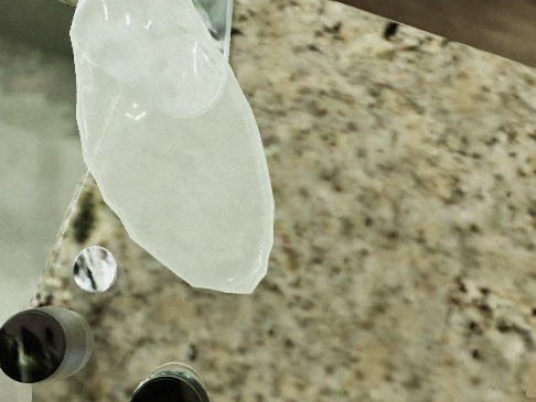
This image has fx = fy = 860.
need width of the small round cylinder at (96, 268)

roughly 4.3 centimetres

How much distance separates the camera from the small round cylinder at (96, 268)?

Approximately 84.2 centimetres.

